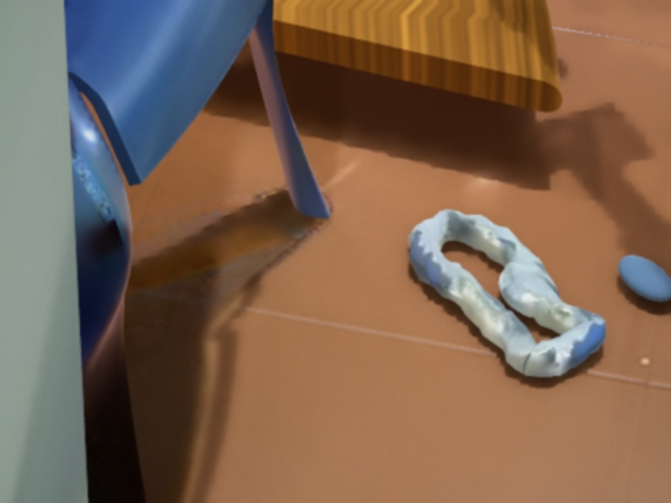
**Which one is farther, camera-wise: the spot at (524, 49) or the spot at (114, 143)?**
spot at (524, 49)

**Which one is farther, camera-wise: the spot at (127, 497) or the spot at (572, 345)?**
spot at (572, 345)

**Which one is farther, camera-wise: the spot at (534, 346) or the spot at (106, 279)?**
spot at (534, 346)

